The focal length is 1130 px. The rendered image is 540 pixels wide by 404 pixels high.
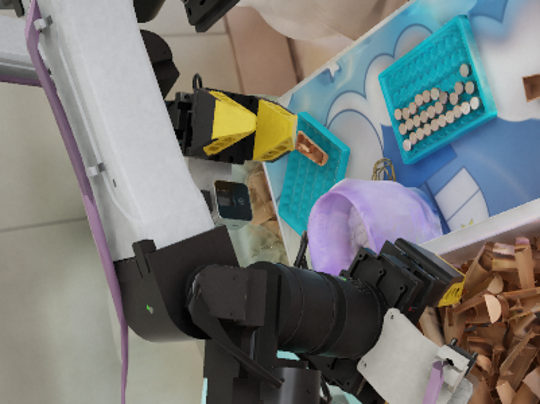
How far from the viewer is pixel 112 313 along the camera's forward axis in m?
1.863

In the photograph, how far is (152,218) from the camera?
2.253 feet

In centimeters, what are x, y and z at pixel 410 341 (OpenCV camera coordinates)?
(9.6, 9.6, 77.2)

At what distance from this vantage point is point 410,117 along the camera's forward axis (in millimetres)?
1054

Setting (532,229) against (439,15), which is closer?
(532,229)

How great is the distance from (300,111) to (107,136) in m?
0.559

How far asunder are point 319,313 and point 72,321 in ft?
3.762

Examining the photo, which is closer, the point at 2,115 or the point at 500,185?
the point at 500,185

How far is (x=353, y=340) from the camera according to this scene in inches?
30.52

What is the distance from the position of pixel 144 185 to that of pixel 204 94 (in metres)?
0.355

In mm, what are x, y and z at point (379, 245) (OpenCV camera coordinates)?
(96, 39, 992)

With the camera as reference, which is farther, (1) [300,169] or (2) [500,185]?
(1) [300,169]

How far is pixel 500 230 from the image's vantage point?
82.3 cm

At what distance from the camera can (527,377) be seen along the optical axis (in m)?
0.821

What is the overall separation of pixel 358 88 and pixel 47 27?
0.491 metres

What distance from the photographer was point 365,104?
1.125 meters

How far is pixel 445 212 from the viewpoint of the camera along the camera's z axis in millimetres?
1042
